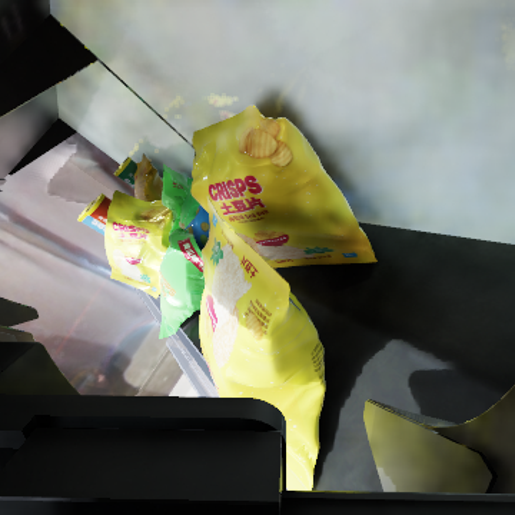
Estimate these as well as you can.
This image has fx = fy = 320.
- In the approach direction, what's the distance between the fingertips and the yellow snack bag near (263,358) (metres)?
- Approximately 0.064 metres
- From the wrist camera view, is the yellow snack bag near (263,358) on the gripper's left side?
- Yes
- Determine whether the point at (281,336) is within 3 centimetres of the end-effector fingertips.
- No
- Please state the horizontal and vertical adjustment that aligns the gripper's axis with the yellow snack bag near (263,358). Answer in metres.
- Left by 0.018 metres, down by 0.028 metres
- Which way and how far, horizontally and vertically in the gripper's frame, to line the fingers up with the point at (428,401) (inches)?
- Right by 4.4 inches, down by 3.4 inches
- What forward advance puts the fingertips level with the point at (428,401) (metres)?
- Approximately 0.080 metres
